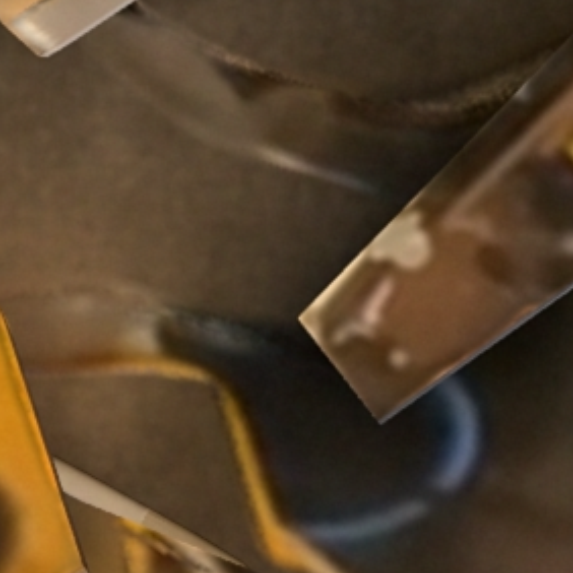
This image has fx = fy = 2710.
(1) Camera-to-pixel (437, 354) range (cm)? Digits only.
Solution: 45.8
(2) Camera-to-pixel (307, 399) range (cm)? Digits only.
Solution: 46.6
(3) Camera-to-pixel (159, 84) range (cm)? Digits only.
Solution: 47.7
